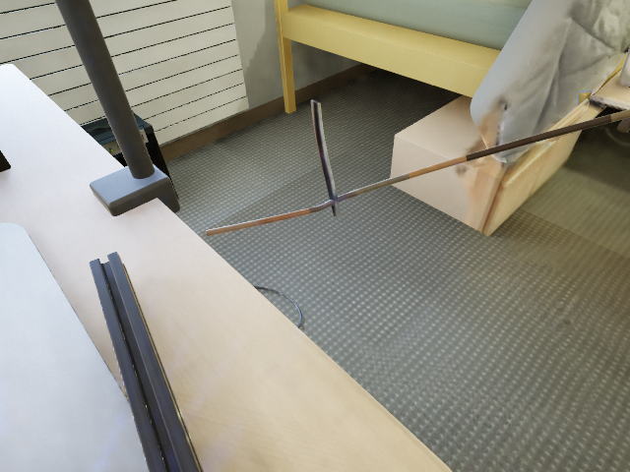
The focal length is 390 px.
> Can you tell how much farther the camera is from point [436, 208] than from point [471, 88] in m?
0.24 metres.
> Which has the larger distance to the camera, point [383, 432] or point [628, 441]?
Point [628, 441].
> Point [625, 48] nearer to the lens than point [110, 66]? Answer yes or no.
No.
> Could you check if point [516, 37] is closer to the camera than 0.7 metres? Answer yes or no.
No.
